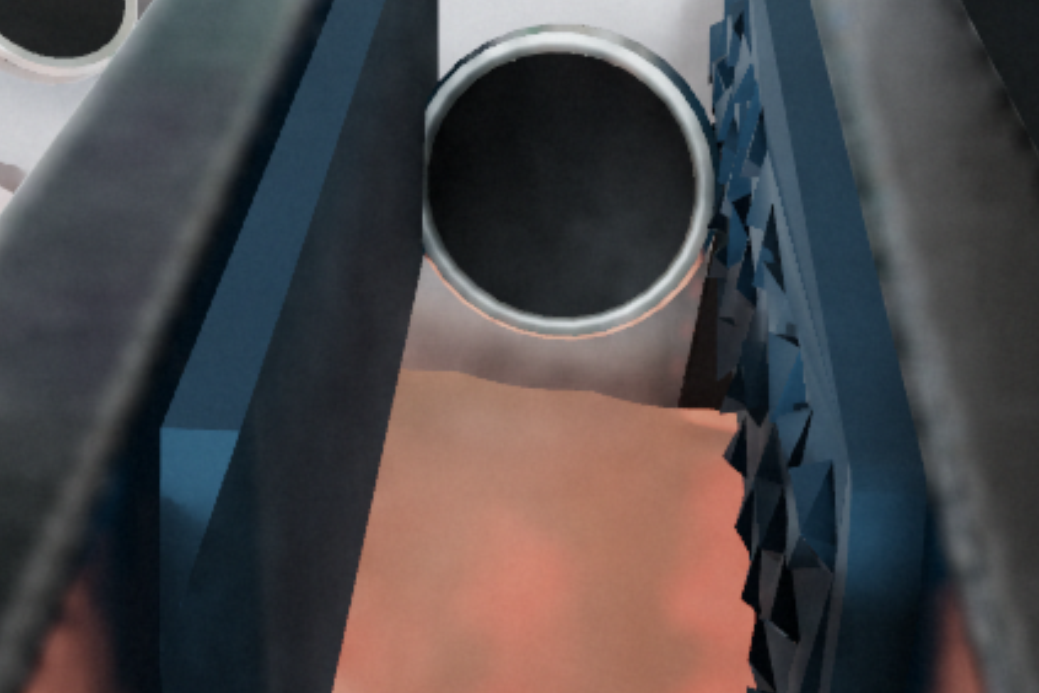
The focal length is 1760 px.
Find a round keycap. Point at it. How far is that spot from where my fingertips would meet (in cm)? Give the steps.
Where the fingertips would meet: pixel (574, 24), depth ≈ 9.6 cm
Round keycap: pixel (605, 192), depth ≈ 9.0 cm
Ahead = object depth - fingertip depth = 9.0 - 9.6 = -0.6 cm
Right of the fingertips ≈ 0.2 cm
Down from the fingertips ≈ 0.9 cm
Distance = sqrt(ahead^2 + right^2 + down^2) = sqrt((-0.6)^2 + 0.2^2 + 0.9^2) = 1.1 cm
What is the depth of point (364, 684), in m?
0.142
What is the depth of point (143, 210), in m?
0.055
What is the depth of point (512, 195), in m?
0.091
